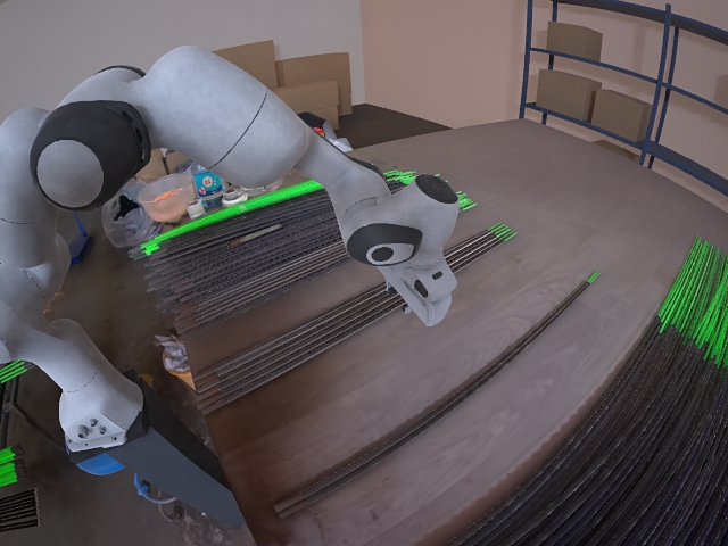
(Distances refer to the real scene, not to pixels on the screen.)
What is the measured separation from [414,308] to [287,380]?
28.3 cm

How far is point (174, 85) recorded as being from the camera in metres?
0.24

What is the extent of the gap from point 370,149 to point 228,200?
0.74 meters

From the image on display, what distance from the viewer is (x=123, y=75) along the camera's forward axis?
25.5cm

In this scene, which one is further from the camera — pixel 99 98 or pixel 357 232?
pixel 357 232

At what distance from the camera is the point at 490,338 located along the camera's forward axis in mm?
692

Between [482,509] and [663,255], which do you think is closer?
[482,509]

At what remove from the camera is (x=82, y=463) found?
0.65 metres

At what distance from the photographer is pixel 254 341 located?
71.7cm

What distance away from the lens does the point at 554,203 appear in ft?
3.76

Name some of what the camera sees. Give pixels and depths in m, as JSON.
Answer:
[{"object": "thin dark rod", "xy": [357, 297], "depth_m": 0.799}]

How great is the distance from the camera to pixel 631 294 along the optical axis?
0.75 m

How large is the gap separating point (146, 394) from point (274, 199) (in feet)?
2.62

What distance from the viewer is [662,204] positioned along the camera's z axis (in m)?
1.17

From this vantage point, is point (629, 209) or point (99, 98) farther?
point (629, 209)

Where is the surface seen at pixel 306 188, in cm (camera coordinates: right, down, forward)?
(-22.0, -32.5, 128.0)

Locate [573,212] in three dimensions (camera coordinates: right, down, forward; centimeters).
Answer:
(77.3, -22.4, 109.4)

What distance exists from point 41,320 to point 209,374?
1.204 ft
